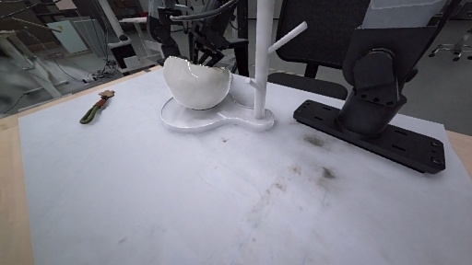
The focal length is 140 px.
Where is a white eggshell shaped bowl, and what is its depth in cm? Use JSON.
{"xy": [206, 85], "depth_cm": 25.2}
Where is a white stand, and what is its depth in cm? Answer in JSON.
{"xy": [181, 120], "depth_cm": 29.3}
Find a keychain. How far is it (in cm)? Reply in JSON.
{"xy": [104, 97], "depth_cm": 39.3}
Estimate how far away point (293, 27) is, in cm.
80.6
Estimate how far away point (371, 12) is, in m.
0.149
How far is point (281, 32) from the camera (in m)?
0.839
